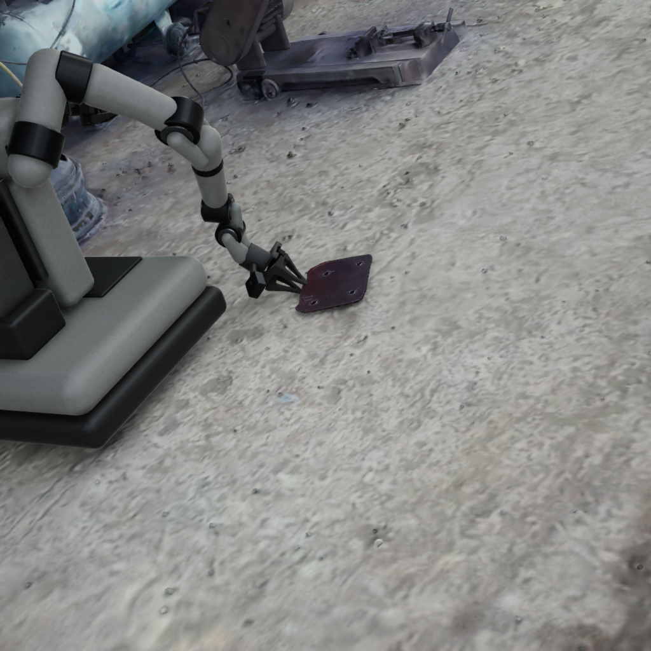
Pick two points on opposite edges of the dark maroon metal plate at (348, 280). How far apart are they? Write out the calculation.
Actual size ≈ 15.1 cm
Opposite edges: (301, 290), (368, 276)
Size in the image = √((368 − 301)² + (290 − 276)²) = 68 px
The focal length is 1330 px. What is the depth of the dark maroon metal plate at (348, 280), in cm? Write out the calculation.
Distance from the camera = focal length × actual size / size in the image = 1330 × 15.1 / 68 = 295.3 cm
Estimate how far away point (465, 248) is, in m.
2.844
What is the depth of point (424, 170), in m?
3.236
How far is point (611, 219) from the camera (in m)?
2.763
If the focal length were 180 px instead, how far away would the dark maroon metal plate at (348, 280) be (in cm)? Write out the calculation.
Distance from the camera = focal length × actual size / size in the image = 180 × 15.1 / 68 = 40.0 cm
